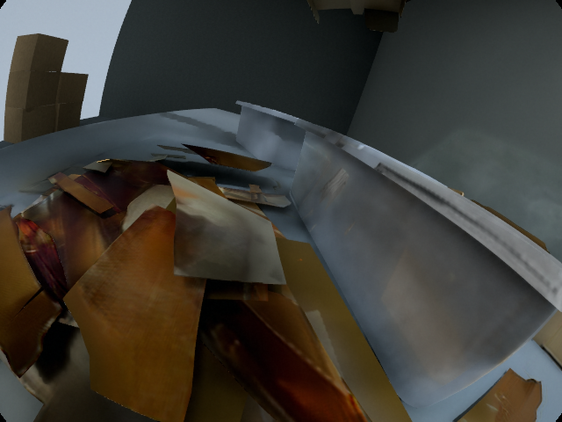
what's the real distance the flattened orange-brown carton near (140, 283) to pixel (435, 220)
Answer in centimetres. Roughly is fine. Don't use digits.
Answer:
eleven centimetres
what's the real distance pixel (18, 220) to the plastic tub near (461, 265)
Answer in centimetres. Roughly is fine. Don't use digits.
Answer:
twenty-two centimetres
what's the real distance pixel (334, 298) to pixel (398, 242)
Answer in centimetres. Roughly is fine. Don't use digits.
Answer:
four centimetres
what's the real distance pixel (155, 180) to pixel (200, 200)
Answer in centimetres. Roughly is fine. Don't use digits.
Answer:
seven centimetres
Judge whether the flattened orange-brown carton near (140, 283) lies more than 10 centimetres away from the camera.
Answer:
no
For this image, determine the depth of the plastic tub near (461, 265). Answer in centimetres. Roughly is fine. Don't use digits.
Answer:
seven centimetres
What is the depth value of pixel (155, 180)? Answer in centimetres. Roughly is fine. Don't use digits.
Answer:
sixteen centimetres
